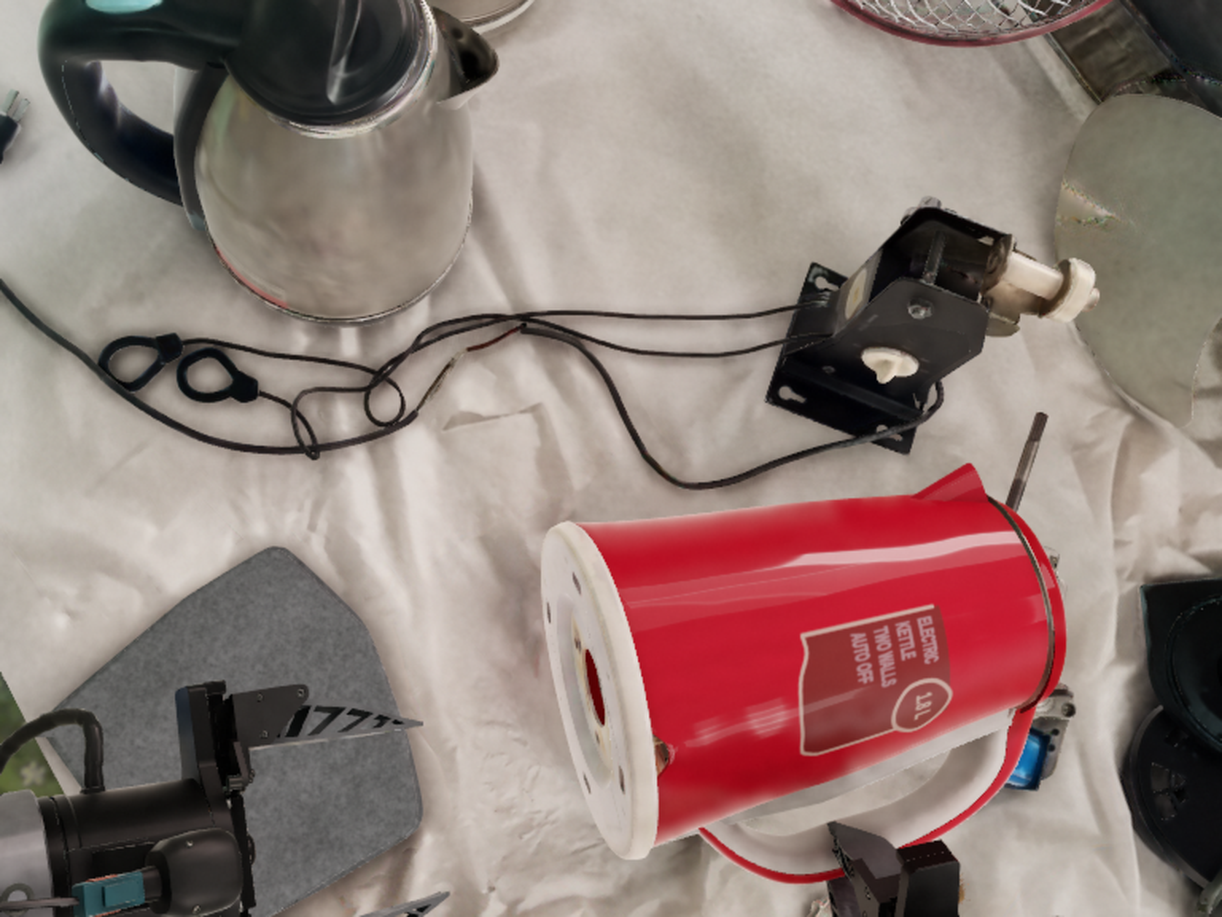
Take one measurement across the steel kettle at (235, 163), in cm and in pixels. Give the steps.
Real size ≈ 21.6 cm
Endpoints: (101, 163), (472, 163)
Size in the image = 472 - 101 = 371 px
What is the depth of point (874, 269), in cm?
74.3
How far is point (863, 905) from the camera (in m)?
0.595
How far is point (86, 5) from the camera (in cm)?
56.6
